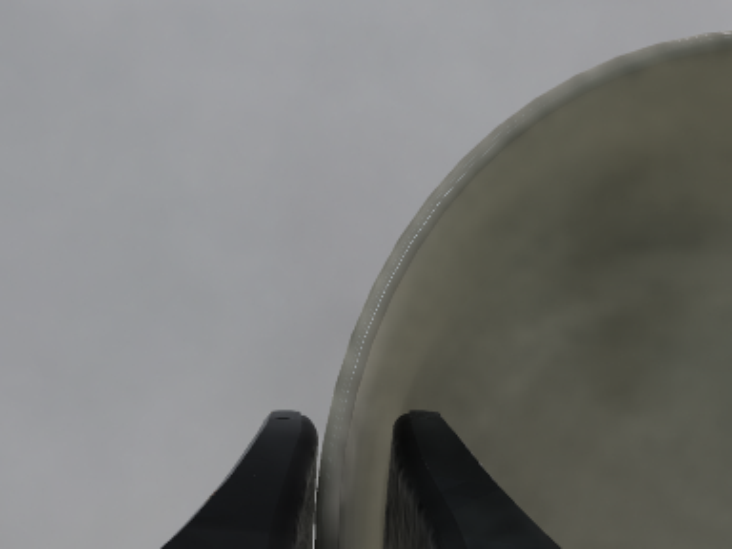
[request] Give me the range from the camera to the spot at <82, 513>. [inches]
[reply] 16.7
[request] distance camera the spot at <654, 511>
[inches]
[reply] 6.3
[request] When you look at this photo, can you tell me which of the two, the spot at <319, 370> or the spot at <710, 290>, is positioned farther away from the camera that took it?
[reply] spot at <319, 370>
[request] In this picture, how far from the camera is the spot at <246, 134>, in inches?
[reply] 17.0
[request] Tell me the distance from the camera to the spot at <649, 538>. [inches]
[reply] 6.3
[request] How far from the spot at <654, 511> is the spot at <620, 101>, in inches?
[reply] 2.6
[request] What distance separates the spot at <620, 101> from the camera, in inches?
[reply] 5.1
